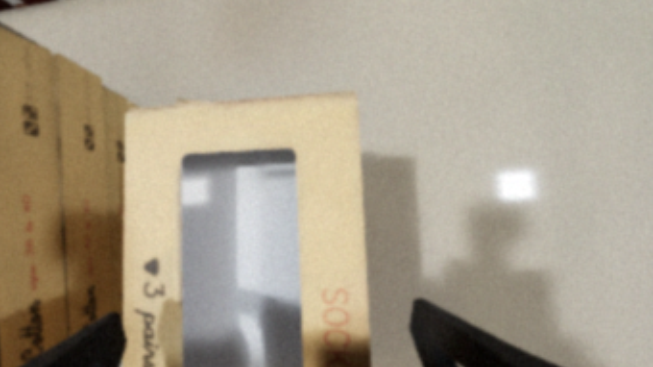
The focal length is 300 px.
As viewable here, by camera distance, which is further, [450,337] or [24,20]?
[24,20]

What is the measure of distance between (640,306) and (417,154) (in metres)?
0.182

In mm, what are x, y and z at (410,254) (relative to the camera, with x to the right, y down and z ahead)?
(60, 56, 252)

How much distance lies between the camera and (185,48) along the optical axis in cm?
26.1

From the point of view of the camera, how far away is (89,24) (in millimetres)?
260

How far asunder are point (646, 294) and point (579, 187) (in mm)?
84

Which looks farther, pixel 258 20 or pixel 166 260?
pixel 258 20

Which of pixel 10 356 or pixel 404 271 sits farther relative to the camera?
pixel 404 271

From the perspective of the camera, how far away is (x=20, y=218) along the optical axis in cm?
12.1

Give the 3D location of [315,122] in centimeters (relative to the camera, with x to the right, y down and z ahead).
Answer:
(-0.6, -2.3, 11.6)

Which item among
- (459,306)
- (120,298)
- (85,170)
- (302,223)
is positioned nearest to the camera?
(302,223)

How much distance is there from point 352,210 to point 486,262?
184 mm

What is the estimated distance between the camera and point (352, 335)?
0.362 feet

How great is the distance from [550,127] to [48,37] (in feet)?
1.503

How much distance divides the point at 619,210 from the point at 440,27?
0.188m

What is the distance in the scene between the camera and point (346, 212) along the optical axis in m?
0.113

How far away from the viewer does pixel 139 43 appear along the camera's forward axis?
260 mm

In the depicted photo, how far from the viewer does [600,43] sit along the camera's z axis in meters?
0.269

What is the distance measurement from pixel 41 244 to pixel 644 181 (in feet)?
1.286

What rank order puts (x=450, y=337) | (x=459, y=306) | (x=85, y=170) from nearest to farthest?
(x=450, y=337)
(x=85, y=170)
(x=459, y=306)

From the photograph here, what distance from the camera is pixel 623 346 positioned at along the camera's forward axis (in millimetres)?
252

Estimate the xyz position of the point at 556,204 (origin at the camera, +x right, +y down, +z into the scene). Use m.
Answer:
(0.164, 0.016, 0.259)

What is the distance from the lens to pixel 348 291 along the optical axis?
111mm
